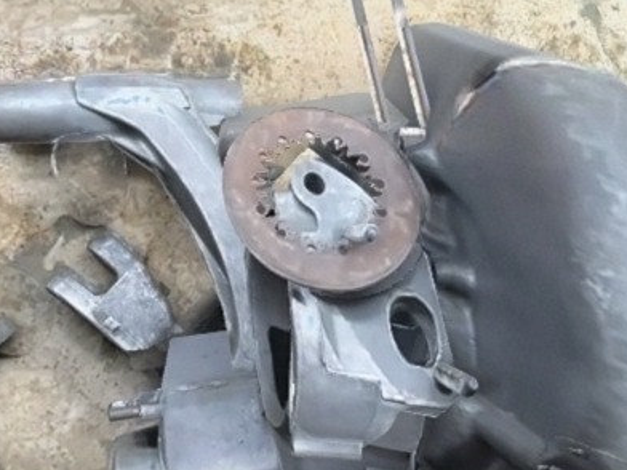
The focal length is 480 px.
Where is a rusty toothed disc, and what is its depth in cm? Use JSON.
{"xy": [279, 128], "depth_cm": 26.3}
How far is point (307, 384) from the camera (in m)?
0.212
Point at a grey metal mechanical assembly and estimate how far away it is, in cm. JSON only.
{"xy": [314, 434], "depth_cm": 23.0}
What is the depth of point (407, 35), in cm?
27.6
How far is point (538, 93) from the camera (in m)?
0.184
